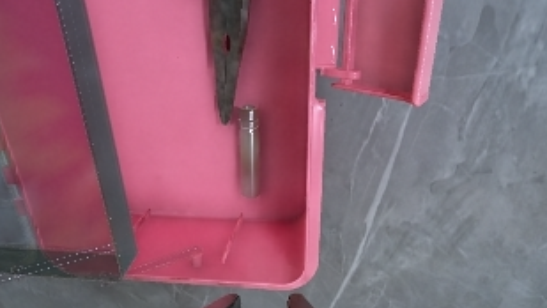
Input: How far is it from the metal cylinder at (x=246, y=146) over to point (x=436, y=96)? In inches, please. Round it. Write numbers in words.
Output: Four inches.
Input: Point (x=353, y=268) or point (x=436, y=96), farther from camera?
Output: Point (x=353, y=268).
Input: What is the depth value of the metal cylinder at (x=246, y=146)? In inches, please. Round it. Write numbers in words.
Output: Ten inches.
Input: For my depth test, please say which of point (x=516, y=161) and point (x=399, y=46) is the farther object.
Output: Point (x=516, y=161).
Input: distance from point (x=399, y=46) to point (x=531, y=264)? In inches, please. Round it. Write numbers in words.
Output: Eight inches.
